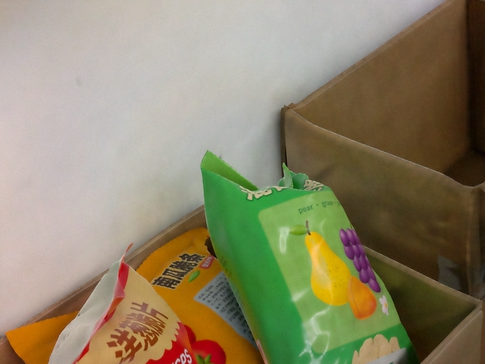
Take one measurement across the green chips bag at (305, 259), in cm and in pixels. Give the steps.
Actual size ~ 8.5 cm
Opposite edges: (233, 293), (358, 236)
Size in the image = sqrt((358 - 233)**2 + (293 - 236)**2) = 137 px
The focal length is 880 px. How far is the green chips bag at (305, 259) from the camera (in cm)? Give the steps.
Depth = focal length * actual size / size in the image = 880 * 8.5 / 137 = 54.6 cm
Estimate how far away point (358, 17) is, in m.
0.703
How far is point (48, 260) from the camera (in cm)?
54.6
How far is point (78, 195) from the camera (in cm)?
54.6
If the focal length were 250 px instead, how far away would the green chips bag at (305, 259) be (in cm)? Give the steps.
Depth = focal length * actual size / size in the image = 250 * 8.5 / 137 = 15.5 cm
